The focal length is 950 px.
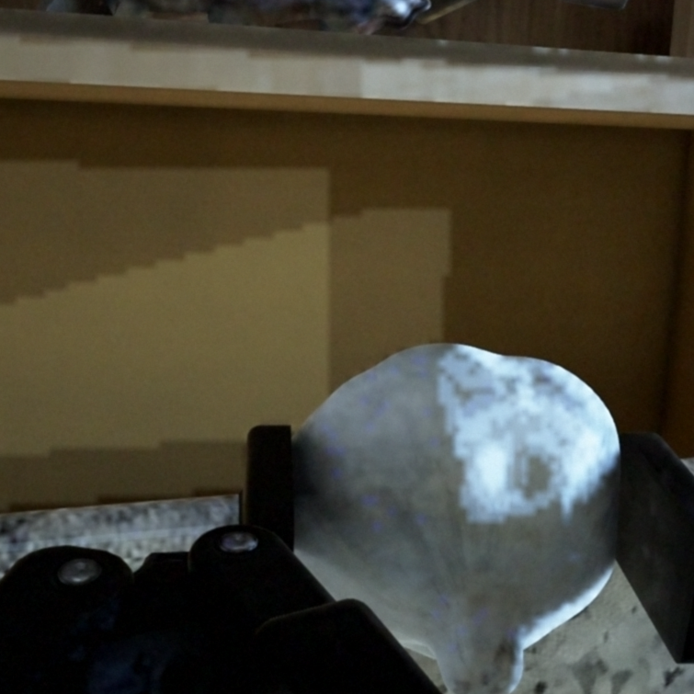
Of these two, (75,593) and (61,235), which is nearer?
(75,593)

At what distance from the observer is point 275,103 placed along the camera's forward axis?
1.050 feet

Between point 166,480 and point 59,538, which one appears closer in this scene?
point 59,538

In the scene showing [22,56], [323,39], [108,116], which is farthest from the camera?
[108,116]

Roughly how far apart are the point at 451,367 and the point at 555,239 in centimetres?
27.8

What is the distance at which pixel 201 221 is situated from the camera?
1.203 feet

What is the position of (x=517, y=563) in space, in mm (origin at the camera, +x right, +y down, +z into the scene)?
(26, 33, 146)

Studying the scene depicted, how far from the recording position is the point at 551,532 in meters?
0.147

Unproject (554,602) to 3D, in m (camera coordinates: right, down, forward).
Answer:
(0.033, 0.041, 0.150)

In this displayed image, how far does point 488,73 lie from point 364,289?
132mm

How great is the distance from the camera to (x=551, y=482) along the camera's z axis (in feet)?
0.482

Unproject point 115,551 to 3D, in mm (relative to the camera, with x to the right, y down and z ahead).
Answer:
(-51, 45, 211)

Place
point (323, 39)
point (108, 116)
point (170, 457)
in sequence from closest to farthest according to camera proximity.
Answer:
point (323, 39)
point (108, 116)
point (170, 457)

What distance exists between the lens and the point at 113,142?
1.153 ft

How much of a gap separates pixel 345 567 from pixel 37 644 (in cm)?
6.6

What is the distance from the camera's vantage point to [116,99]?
0.329 m

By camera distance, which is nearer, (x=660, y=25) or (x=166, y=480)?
(x=166, y=480)

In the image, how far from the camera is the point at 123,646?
11.0cm

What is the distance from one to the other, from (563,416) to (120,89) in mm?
173

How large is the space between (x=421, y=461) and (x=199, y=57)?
0.502 feet

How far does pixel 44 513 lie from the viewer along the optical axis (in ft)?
0.714

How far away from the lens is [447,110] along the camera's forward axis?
331 millimetres
